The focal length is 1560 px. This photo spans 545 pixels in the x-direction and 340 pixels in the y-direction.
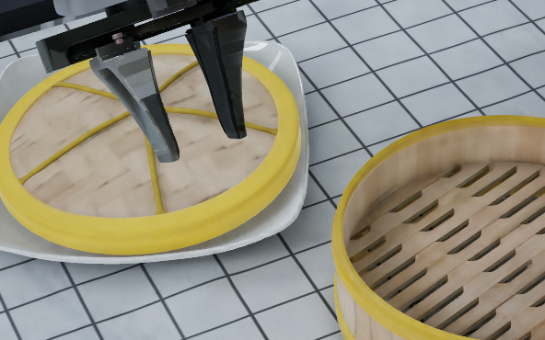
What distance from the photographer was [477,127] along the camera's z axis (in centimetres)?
104.8

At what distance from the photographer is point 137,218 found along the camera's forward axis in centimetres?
103.2

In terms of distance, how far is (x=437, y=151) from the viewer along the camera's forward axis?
1.053 metres

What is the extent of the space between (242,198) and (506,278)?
0.606 feet

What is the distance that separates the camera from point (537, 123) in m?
1.040

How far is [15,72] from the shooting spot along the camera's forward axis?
3.901 feet

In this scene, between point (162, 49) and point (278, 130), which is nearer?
point (278, 130)

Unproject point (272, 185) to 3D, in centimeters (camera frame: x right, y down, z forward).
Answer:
(0.0, 1.0, 105.9)

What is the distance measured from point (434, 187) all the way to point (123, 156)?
21.3 cm

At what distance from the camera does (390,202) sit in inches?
41.11

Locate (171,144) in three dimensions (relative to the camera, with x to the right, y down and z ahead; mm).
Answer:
(-58, -15, 896)

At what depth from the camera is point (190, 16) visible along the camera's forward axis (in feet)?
2.920

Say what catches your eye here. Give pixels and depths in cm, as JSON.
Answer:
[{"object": "bamboo steamer basket", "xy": [420, 184], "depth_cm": 105.7}]

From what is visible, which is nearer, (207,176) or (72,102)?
(207,176)

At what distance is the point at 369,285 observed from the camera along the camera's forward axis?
98.5 cm

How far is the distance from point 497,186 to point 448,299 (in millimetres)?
111

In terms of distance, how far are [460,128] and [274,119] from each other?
0.139 m

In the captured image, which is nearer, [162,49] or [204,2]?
[204,2]
